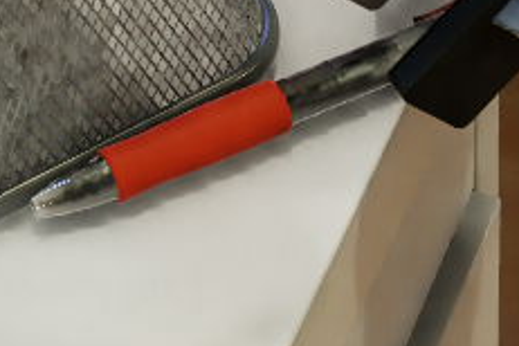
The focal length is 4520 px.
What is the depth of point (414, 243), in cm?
104.2
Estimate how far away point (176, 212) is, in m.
0.89
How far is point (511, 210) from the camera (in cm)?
185.1
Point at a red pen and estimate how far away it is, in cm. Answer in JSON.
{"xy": [320, 93], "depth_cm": 89.7}
